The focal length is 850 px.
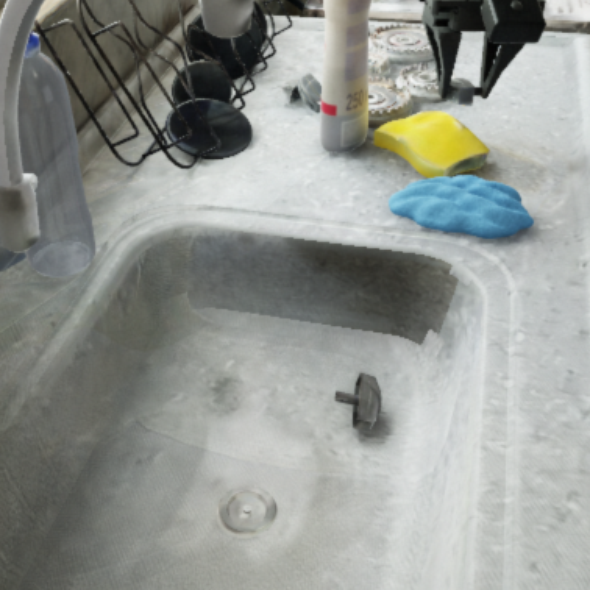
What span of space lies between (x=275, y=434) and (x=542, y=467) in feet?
0.78

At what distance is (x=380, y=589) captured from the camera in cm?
62.4

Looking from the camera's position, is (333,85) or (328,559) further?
(333,85)

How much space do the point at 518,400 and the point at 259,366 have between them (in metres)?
0.26

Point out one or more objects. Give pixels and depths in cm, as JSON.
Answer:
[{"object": "yellow sponge", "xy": [445, 142], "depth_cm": 86.5}, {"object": "grey knob", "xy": [369, 411], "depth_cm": 73.2}, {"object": "bottle", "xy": [341, 72], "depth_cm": 84.0}]

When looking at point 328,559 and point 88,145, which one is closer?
point 328,559

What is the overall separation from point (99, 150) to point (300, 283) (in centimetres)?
27.6

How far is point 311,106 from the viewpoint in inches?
38.09

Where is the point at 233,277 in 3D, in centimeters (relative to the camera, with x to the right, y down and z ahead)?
(-6.0, -1.8, 82.3)

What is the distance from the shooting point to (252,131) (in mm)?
920

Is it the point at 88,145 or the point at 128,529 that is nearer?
the point at 128,529

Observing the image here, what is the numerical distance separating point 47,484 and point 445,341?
36.4cm

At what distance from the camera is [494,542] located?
0.54m

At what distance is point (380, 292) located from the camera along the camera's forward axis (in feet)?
2.62

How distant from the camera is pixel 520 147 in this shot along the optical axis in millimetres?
911

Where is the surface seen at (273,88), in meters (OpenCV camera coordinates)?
(-0.026, -0.253, 1.024)

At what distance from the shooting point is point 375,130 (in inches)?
35.51

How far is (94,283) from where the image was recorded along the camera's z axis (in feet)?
2.40
